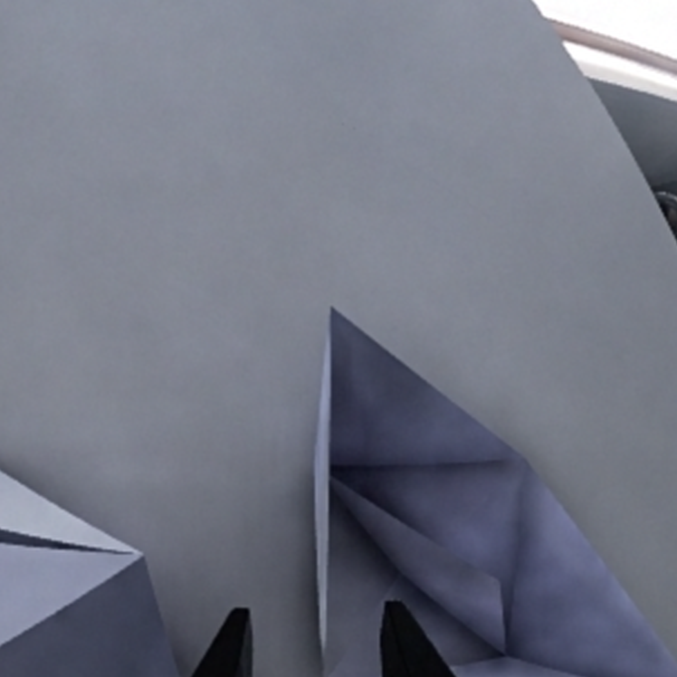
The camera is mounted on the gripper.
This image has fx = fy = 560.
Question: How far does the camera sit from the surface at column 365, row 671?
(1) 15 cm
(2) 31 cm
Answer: (1)

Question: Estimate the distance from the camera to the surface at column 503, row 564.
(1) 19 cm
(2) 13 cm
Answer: (1)

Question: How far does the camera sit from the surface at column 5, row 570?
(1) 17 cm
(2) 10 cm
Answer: (2)

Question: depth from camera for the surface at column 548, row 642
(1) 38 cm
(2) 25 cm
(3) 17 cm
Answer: (3)

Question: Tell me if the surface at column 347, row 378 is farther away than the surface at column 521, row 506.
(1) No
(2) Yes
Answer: (1)

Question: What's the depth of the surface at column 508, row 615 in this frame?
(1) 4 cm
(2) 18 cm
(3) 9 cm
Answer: (2)

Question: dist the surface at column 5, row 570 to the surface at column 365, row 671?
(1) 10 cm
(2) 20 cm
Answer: (1)

